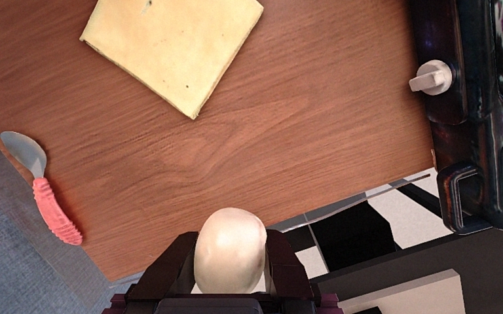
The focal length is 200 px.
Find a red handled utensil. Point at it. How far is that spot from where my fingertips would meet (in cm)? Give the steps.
Where the fingertips would meet: pixel (231, 243), depth ≈ 12.7 cm
Red handled utensil: pixel (32, 155), depth ≈ 19.6 cm
Forward = object depth - fingertip depth = 19.6 - 12.7 = 6.9 cm
Right of the fingertips ≈ -20.4 cm
Down from the fingertips ≈ -5.7 cm
Straight-line distance = √(forward² + right² + down²) = √(6.9² + (-20.4)² + (-5.7)²) = 22.3 cm
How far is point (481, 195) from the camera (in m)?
0.166
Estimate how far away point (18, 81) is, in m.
0.177
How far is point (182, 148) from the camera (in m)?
0.196
